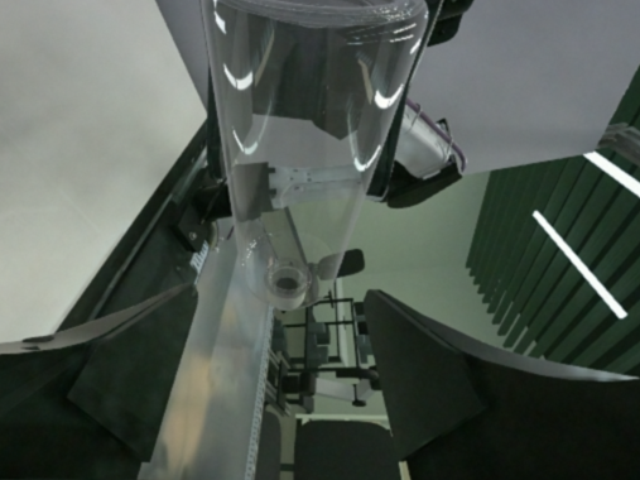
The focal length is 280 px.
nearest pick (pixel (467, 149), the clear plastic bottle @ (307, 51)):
The clear plastic bottle @ (307, 51).
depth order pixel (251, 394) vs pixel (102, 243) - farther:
Pixel (251, 394).
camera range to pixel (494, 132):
76 centimeters.
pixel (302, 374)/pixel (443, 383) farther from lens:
Pixel (302, 374).
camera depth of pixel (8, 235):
21 centimeters.
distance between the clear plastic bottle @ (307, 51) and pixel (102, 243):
36 centimeters.
